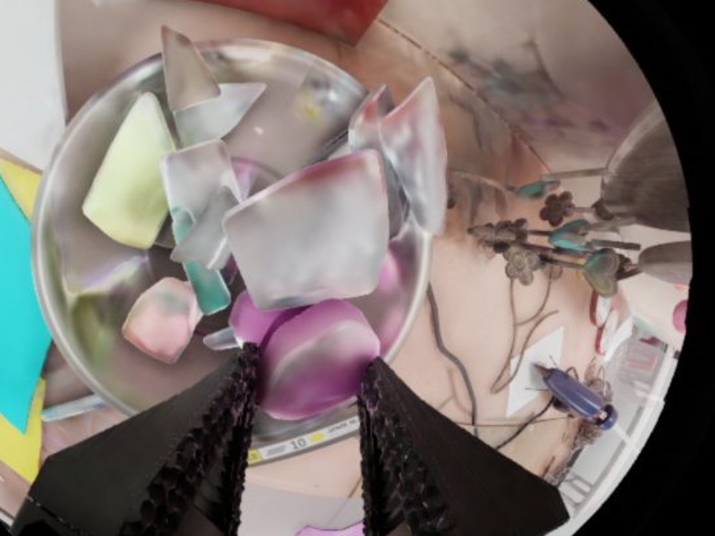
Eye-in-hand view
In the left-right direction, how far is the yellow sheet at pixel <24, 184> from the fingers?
Left: 0.175 m.
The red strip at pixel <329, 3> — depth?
0.123 m.
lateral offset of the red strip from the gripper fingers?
Right: 0.007 m.
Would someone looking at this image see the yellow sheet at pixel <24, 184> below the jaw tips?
No.
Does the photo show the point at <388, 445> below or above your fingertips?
Below.
